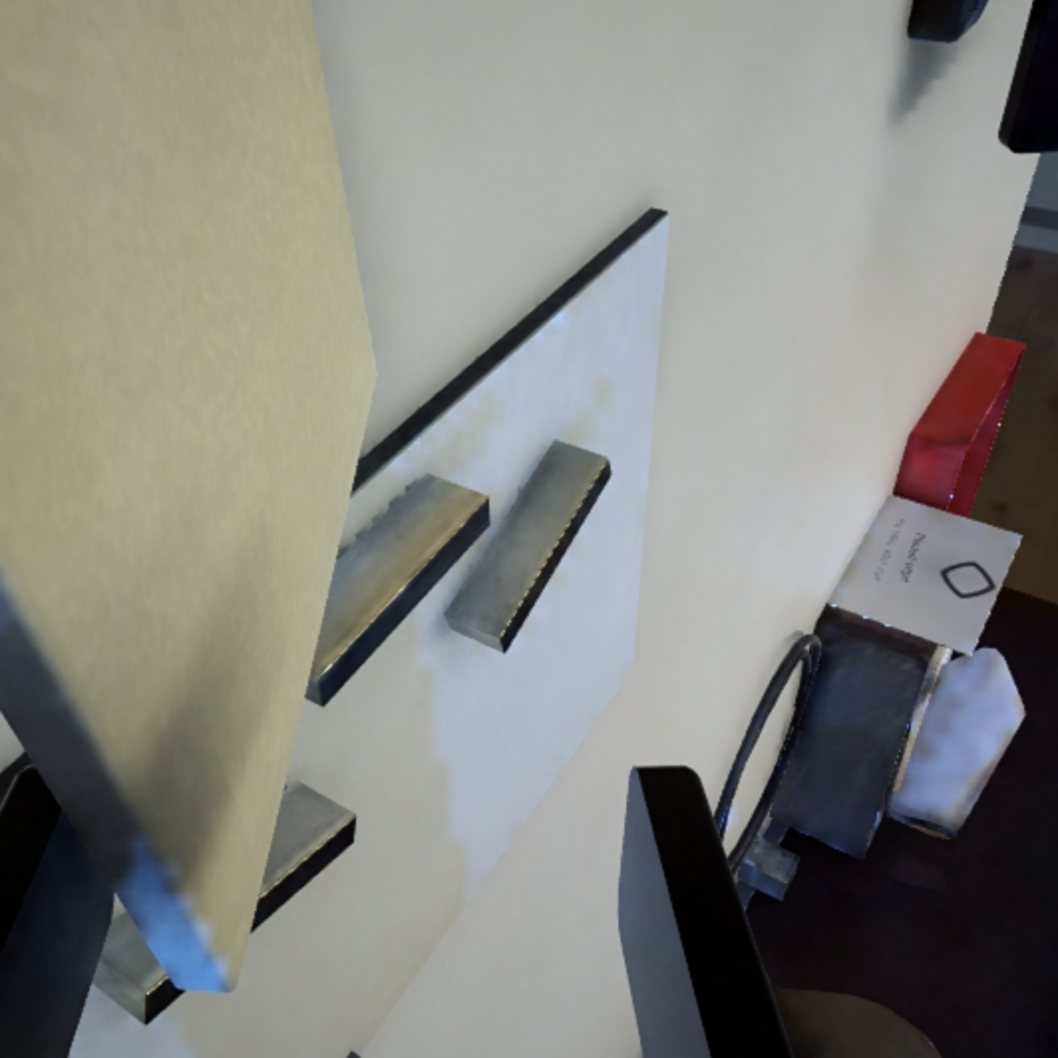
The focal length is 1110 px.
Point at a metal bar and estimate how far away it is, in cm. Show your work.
Location: (358, 583)
Edge pixels: (346, 551), (411, 610)
Size in pixels = √((411 − 346)² + (610 − 551)²) = 88 px
Real size ≈ 1.8 cm
Distance from the camera = focal length × real size ÷ size in pixels = 1110 × 1.8 ÷ 88 = 22.7 cm
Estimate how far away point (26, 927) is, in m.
0.09
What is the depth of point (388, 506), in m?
0.24
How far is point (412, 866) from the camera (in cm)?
31.2
